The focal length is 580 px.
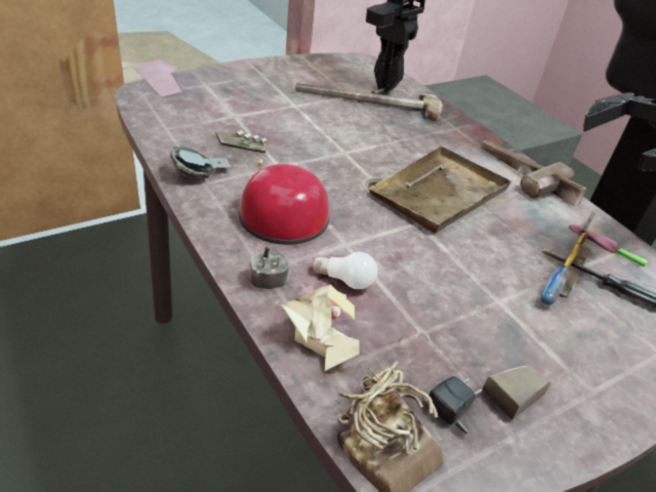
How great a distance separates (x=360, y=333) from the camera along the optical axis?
2.717 feet

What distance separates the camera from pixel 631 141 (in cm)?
145.9

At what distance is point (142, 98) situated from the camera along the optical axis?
4.225 feet

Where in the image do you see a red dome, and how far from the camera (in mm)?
[275,217], 935 mm

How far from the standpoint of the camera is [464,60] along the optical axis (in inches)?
100.81

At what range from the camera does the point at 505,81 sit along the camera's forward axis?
2.789 meters

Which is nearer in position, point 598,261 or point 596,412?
point 596,412

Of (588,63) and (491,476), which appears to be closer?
(491,476)

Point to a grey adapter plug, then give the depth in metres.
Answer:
(268,276), 0.856 metres

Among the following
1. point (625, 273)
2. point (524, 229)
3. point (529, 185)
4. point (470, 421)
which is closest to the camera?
point (470, 421)

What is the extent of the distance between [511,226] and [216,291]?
0.553m

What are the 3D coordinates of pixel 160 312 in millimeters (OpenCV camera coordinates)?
(-508, 201, 1749)

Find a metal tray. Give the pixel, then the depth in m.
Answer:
(436, 192), 1.117 m

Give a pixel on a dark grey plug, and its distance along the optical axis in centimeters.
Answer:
(453, 391), 73.2 centimeters

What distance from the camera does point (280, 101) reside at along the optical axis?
1.346 metres

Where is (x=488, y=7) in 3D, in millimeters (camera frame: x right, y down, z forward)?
(678, -1008, 2438)

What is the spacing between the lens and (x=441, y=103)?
1378 millimetres

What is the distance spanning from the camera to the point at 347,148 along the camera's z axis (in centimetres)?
121.9

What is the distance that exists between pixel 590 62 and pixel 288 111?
1941mm

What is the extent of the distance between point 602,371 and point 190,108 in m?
0.964

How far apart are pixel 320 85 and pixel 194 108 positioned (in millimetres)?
332
